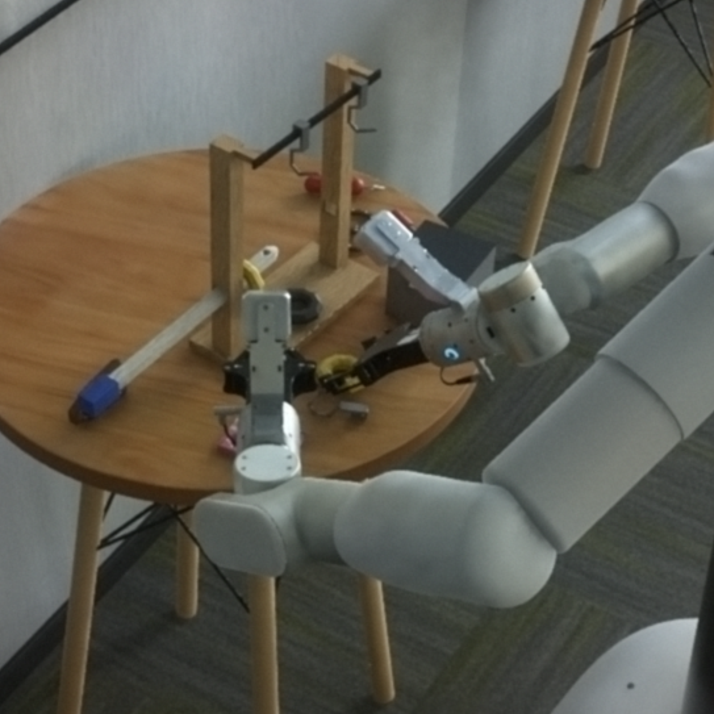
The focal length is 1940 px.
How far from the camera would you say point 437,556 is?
1.386 metres

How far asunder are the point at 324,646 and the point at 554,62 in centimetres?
144.3

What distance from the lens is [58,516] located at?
8.723 feet

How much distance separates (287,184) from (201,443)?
464 millimetres

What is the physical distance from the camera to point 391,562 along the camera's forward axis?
56.72 inches

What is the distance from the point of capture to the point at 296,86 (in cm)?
282.0

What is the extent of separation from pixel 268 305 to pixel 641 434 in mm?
427

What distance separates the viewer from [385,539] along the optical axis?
143.8 cm

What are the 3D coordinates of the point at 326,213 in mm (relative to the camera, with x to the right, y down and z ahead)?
(-34, -159, 2159)

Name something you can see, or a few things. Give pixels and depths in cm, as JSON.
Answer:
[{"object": "stand", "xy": [330, 279], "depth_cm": 218.6}, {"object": "pole", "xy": [90, 396], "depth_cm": 190.7}]

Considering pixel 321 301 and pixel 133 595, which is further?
pixel 133 595

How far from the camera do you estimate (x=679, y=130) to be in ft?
12.588

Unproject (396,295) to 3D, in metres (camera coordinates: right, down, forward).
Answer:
(0.043, -0.068, 2.135)

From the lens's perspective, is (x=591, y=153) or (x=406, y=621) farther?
(x=591, y=153)

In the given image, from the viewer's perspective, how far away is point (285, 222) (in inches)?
89.88

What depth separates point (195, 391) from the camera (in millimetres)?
2053

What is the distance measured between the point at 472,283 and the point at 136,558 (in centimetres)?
98.6

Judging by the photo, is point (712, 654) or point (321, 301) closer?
point (712, 654)
